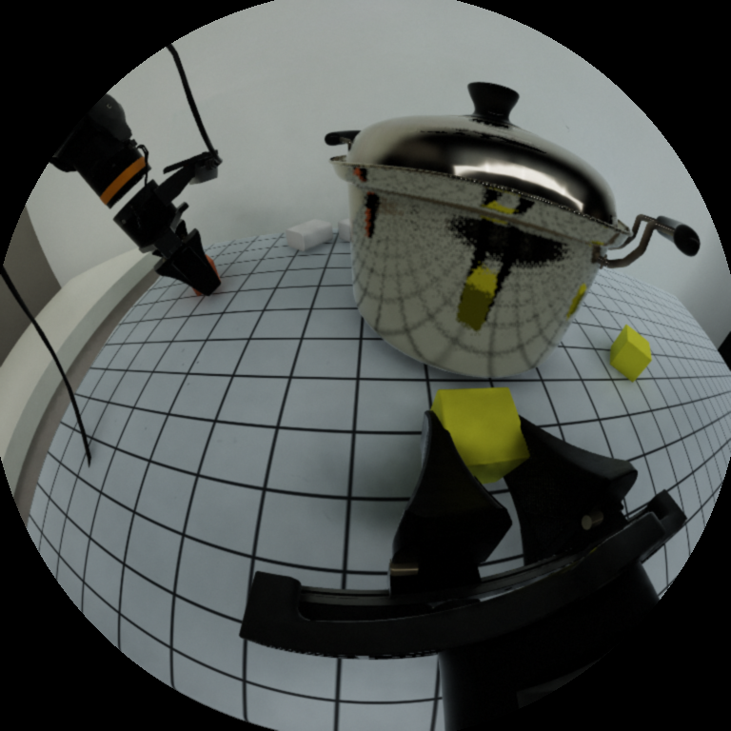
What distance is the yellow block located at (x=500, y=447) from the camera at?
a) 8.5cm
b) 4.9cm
a
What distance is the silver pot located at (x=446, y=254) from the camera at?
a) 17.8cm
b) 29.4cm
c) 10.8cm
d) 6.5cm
c
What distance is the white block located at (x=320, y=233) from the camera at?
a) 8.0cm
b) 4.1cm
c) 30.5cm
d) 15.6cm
c
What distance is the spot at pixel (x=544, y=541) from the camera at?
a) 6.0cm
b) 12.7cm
a
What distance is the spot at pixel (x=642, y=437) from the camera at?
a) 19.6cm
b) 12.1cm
b
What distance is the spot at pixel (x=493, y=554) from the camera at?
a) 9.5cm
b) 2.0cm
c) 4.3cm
a
